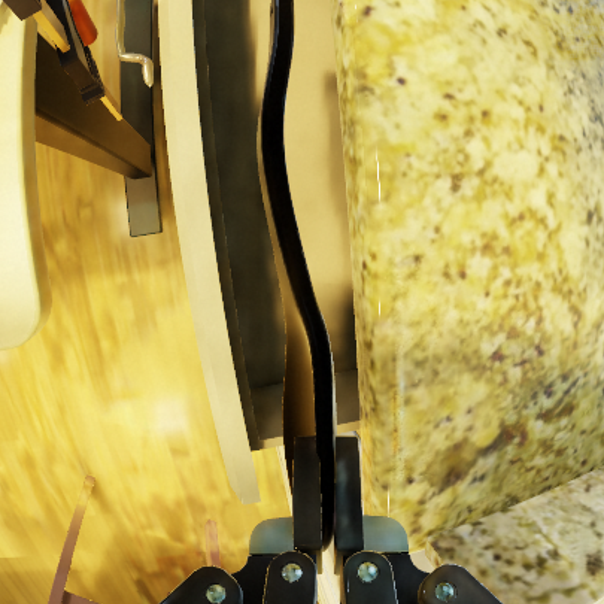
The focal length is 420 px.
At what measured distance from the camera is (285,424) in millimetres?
171

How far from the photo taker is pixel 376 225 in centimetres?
18.1

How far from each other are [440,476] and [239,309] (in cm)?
20.7

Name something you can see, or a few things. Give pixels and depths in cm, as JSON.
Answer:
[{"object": "dark utensil", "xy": [290, 257], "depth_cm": 14.3}]

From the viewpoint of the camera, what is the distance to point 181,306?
1060 millimetres

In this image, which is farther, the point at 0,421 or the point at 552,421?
the point at 0,421

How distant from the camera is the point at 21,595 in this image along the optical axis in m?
1.12

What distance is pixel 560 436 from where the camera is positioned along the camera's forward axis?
237mm

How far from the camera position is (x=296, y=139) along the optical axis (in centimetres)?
32.5

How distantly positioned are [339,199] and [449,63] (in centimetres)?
18.1

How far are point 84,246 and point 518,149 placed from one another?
3.391ft

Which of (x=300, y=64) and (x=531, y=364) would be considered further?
(x=300, y=64)

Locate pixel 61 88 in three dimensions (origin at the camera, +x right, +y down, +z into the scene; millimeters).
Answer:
(-230, -214, 325)

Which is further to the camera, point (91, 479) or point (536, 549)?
point (91, 479)

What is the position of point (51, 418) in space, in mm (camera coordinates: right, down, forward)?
(-740, 313, 1036)

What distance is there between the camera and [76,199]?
3.095 ft

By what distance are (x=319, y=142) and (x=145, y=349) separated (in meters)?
0.89

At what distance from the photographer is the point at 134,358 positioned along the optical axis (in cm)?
106.0
